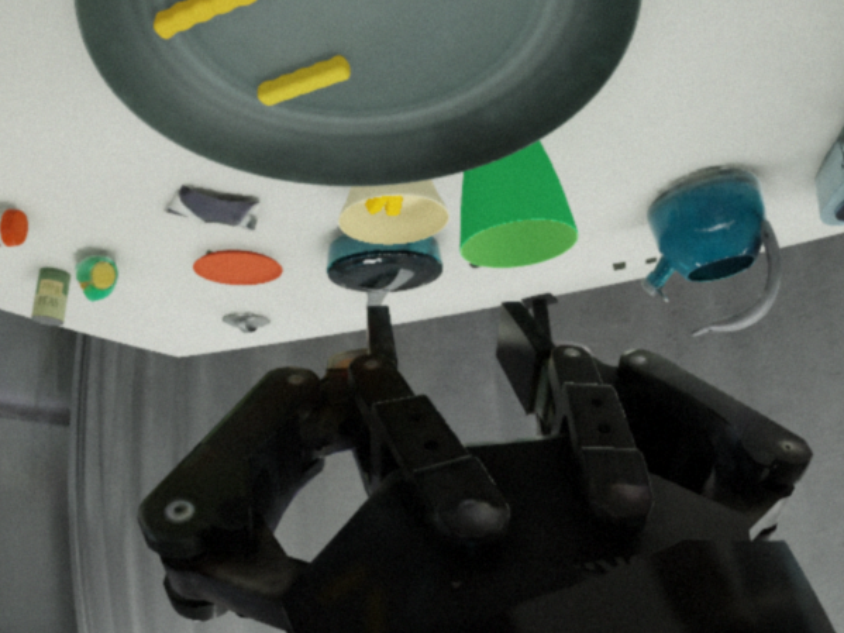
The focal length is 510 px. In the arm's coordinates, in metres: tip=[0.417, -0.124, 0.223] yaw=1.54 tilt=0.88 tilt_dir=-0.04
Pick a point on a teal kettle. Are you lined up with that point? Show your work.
Teal kettle: at (724, 220)
Where the gripper would land if lowered vertically: (409, 16)
Gap right in the picture ~ 0.281 m
Gap up in the picture ~ -0.145 m
Picture right, in the arm's axes = (cos(yaw), sin(yaw)) = (cos(1.54), sin(1.54)) = (0.031, 1.000)
Picture up, in the arm's axes = (-sin(yaw), cos(yaw)) = (-1.000, 0.031)
Move = gap right * picture right + gap up * picture up = 0.281 * (0.031, 1.000) + (-0.145) * (-1.000, 0.031) = (0.154, 0.277) m
Target = tip + move = (0.417, -0.124) + (0.154, 0.277) = (0.571, 0.153) m
Distance to move = sqrt(0.154**2 + 0.277**2) = 0.317 m
Lined up (within 0.02 m)? 0.317 >= 0.02, so no
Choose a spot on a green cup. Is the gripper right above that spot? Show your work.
Green cup: at (524, 231)
Where the gripper would land if lowered vertically: (409, 16)
Gap right in the picture ~ 0.092 m
Gap up in the picture ~ -0.150 m
Picture right, in the arm's axes = (cos(yaw), sin(yaw)) = (cos(1.54), sin(1.54)) = (0.031, 1.000)
Picture up, in the arm's axes = (-sin(yaw), cos(yaw)) = (-1.000, 0.031)
Move = gap right * picture right + gap up * picture up = 0.092 * (0.031, 1.000) + (-0.150) * (-1.000, 0.031) = (0.153, 0.087) m
Target = tip + move = (0.417, -0.124) + (0.153, 0.087) = (0.570, -0.037) m
Distance to move = sqrt(0.153**2 + 0.087**2) = 0.176 m
Lined up (within 0.02 m)? 0.176 >= 0.02, so no
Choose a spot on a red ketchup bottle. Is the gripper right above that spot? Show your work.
Red ketchup bottle: at (7, 234)
Where the gripper would land if lowered vertically: (409, 16)
Gap right in the picture ~ -0.342 m
Gap up in the picture ~ -0.180 m
Picture right, in the arm's axes = (cos(yaw), sin(yaw)) = (cos(1.54), sin(1.54)) = (0.031, 1.000)
Picture up, in the arm's axes = (-sin(yaw), cos(yaw)) = (-1.000, 0.031)
Move = gap right * picture right + gap up * picture up = -0.342 * (0.031, 1.000) + (-0.180) * (-1.000, 0.031) = (0.169, -0.348) m
Target = tip + move = (0.417, -0.124) + (0.169, -0.348) = (0.586, -0.472) m
Distance to move = sqrt(0.169**2 + (-0.348)**2) = 0.387 m
Lined up (within 0.02 m)? 0.387 >= 0.02, so no
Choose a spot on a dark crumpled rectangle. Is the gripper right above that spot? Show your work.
Dark crumpled rectangle: at (237, 216)
Where the gripper would land if lowered vertically: (409, 16)
Gap right in the picture ~ -0.128 m
Gap up in the picture ~ -0.214 m
Picture right, in the arm's axes = (cos(yaw), sin(yaw)) = (cos(1.54), sin(1.54)) = (0.031, 1.000)
Picture up, in the arm's axes = (-sin(yaw), cos(yaw)) = (-1.000, 0.031)
Move = gap right * picture right + gap up * picture up = -0.128 * (0.031, 1.000) + (-0.214) * (-1.000, 0.031) = (0.210, -0.135) m
Target = tip + move = (0.417, -0.124) + (0.210, -0.135) = (0.627, -0.259) m
Distance to move = sqrt(0.210**2 + (-0.135)**2) = 0.250 m
Lined up (within 0.02 m)? 0.250 >= 0.02, so no
